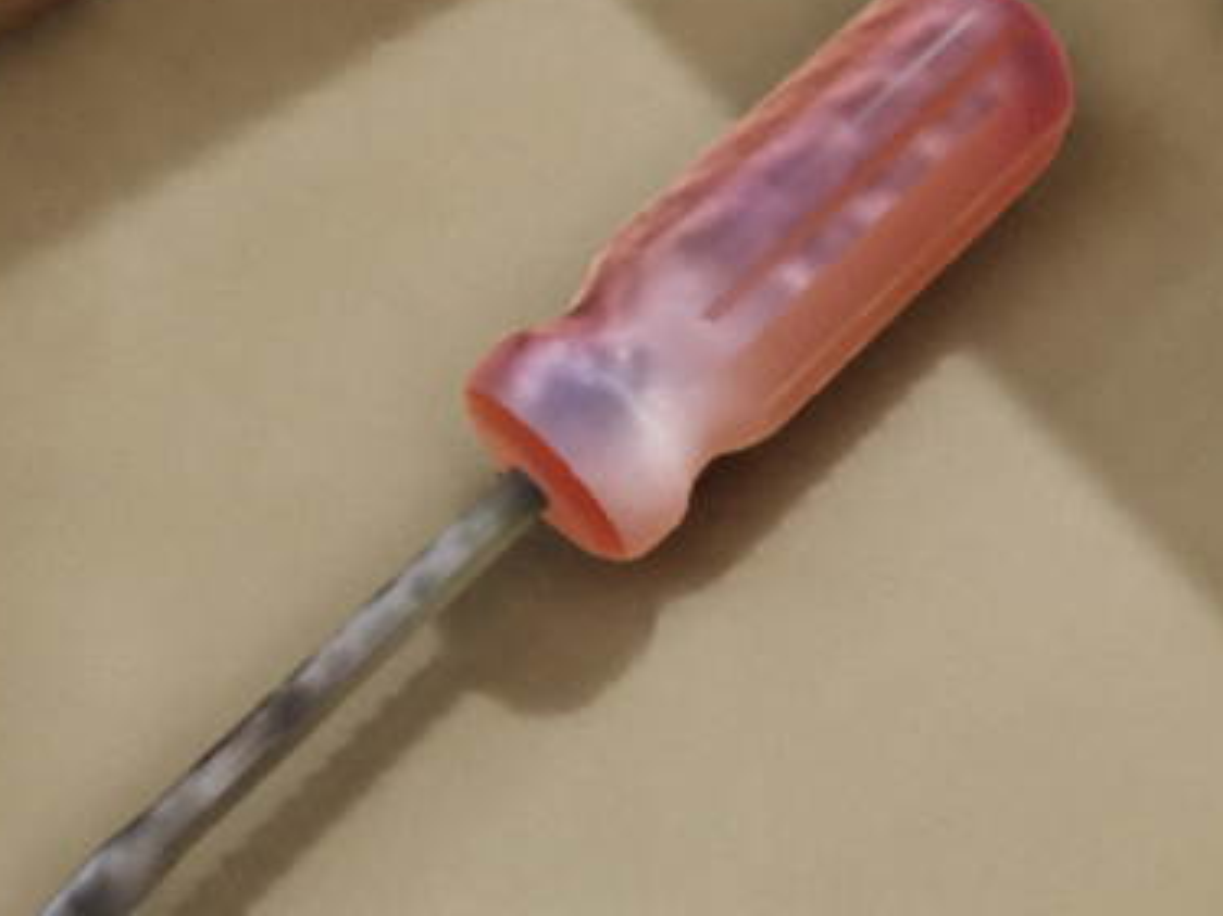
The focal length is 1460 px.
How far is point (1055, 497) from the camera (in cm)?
16.9
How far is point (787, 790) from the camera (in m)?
0.16
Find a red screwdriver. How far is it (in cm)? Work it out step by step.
Location: (660, 327)
Edges: (463, 385), (626, 557)
Size in the image = sqrt((626 - 463)^2 + (557 - 385)^2) = 237 px
Actual size: about 2.6 cm
Depth = focal length * actual size / size in the image = 1460 * 2.6 / 237 = 16.0 cm
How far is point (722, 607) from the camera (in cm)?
16.7
